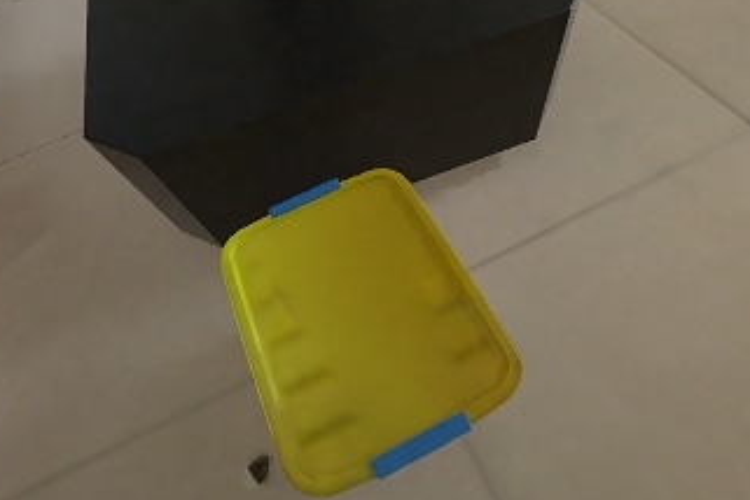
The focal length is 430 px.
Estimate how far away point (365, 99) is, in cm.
47.6
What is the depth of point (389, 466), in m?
0.336
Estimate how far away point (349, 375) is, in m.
0.382
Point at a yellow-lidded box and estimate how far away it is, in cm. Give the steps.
Pixel: (433, 440)
Edge pixels: (374, 471), (468, 420)
Size in pixels = sqrt((468 - 374)**2 + (471 - 420)**2) = 107 px
Actual size ~ 8.3 cm
Distance from the camera = focal length * actual size / size in pixels = 430 * 8.3 / 107 = 33.4 cm
